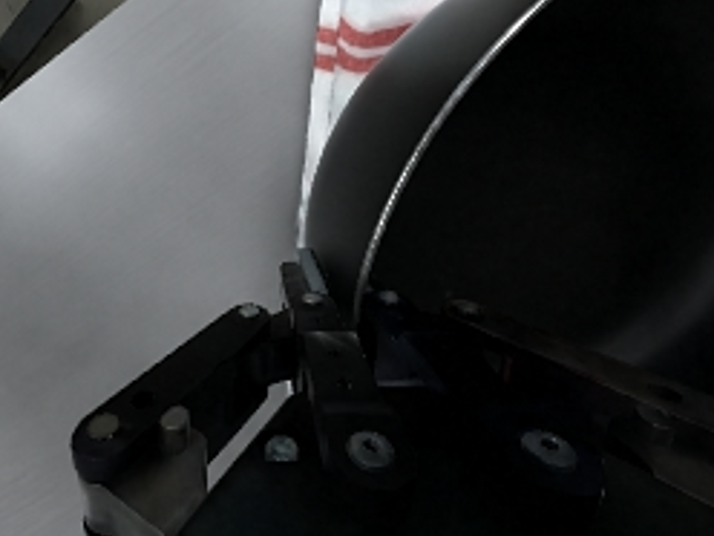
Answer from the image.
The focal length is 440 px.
Operator: Could you check which is nearer to the camera, the spot at pixel [87, 399] or the spot at pixel [10, 41]?
Robot: The spot at pixel [87, 399].
Operator: Which is further into the scene, the spot at pixel [254, 182] or the spot at pixel [346, 525]?
Robot: The spot at pixel [254, 182].
Operator: How far from the camera would you say the spot at pixel [559, 433] is, in centimeters?
Robot: About 8.2 cm.
Operator: As seen in the photo, which lies farther from the camera: the spot at pixel [243, 378] or the spot at pixel [185, 260]?
Robot: The spot at pixel [185, 260].
